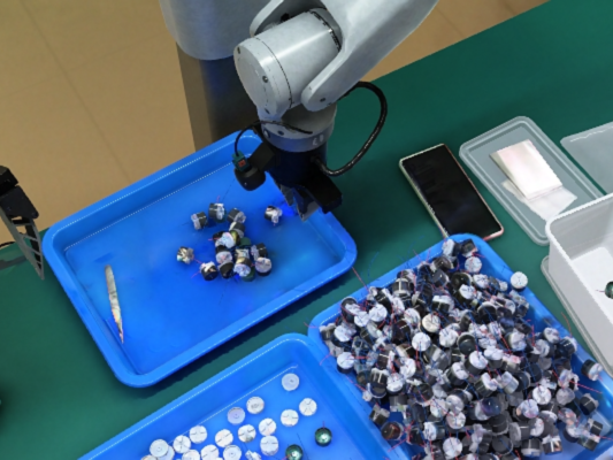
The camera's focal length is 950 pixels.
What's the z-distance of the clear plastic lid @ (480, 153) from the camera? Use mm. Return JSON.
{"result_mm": 1294}
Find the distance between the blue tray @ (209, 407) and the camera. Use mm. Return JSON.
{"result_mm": 1084}
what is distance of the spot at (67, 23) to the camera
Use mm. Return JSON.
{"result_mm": 2509}
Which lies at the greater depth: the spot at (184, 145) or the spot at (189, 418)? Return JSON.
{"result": "spot at (184, 145)"}
